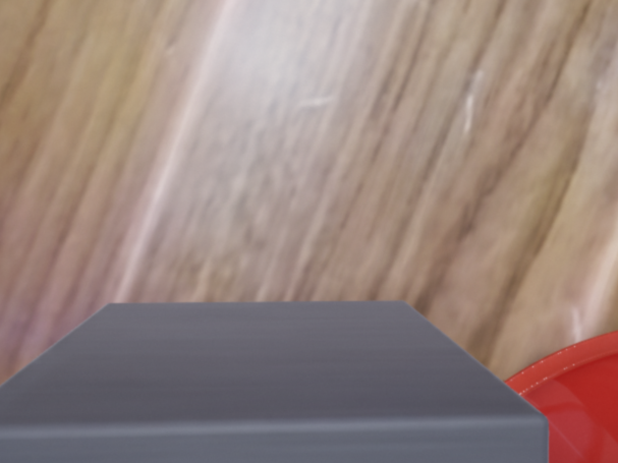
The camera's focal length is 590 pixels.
depth of the spot at (208, 16): 0.136 m
measured depth of the spot at (39, 312): 0.136 m
the spot at (124, 61) range from camera: 0.135 m
larger camera distance the spot at (529, 431) or the spot at (139, 94): the spot at (139, 94)
spatial distance the spot at (124, 61) to the spot at (139, 94): 0.008 m
